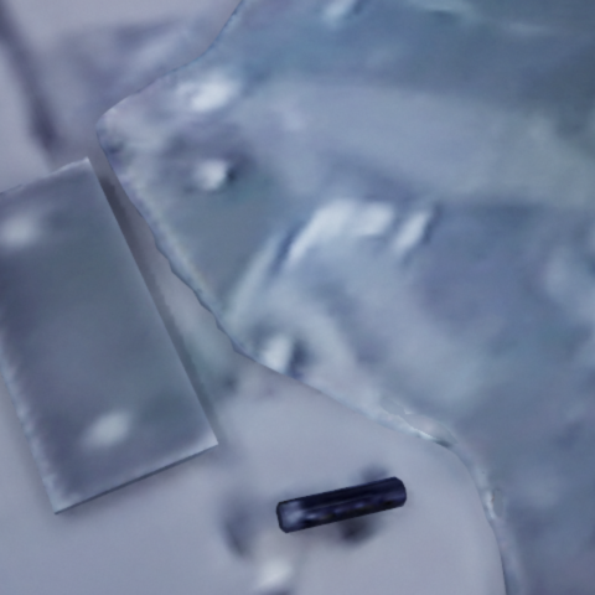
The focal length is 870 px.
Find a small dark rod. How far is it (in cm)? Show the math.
Location: (386, 495)
Endpoints: (277, 518), (406, 490)
Apparent span = sqrt((406 - 277)**2 + (518 - 490)**2) = 132 px
Physical span ~ 2.4 cm
Depth = focal length * physical span / apparent span = 870 * 2.4 / 132 = 15.8 cm
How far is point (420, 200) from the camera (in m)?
0.18
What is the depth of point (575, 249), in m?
0.18
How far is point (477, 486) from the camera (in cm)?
16.7
